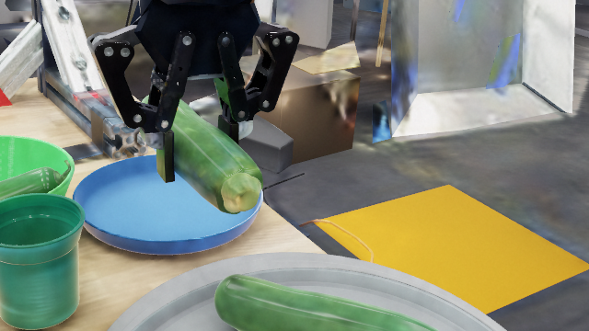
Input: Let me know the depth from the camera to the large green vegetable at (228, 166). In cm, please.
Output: Roughly 41.4 cm
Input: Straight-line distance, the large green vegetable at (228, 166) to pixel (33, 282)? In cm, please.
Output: Roughly 18.2 cm
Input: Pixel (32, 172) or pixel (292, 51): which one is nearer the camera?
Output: Pixel (292, 51)
